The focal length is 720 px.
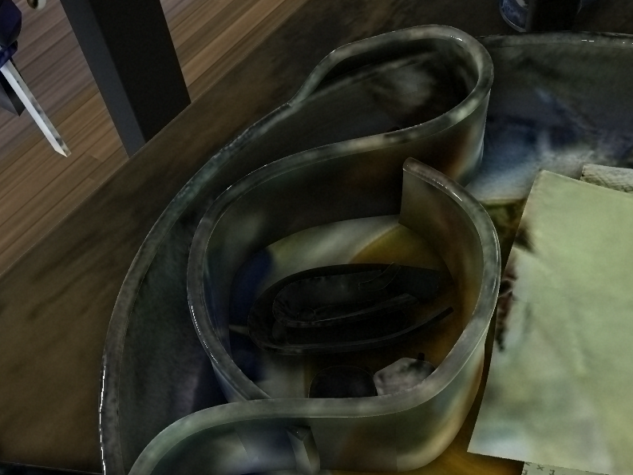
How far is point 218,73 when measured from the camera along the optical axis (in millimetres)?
1577

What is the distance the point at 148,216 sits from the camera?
0.32 m

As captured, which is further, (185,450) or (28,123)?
(28,123)

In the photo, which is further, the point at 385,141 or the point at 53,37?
the point at 53,37

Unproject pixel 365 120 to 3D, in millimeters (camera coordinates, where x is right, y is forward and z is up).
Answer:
(21, 306, 49)

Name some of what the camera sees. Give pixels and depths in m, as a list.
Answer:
- dark sunglasses (309, 331): 0.252 m

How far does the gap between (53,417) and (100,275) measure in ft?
0.21

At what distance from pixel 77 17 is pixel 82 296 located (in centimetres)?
56.2

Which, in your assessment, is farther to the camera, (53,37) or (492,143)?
(53,37)

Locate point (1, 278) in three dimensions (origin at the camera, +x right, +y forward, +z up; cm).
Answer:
(-13.7, 30.5, -1.8)

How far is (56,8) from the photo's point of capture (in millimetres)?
1804

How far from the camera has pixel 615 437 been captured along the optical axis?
0.706 feet

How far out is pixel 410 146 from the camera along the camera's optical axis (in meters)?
0.26

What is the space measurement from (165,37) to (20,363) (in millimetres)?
627

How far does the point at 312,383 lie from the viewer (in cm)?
24.1

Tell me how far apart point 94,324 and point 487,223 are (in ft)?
0.52

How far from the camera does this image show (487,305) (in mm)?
213

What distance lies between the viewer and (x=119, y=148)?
1.46m
